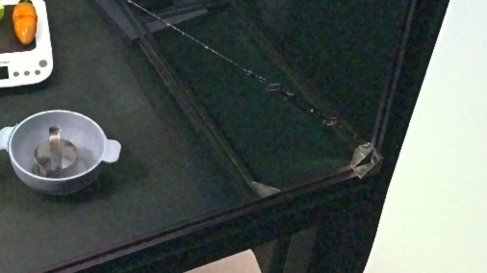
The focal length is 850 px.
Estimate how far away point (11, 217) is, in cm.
103.2
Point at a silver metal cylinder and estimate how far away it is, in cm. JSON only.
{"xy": [43, 152], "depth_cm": 108.6}
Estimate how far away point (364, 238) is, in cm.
120.7
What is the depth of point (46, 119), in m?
1.099
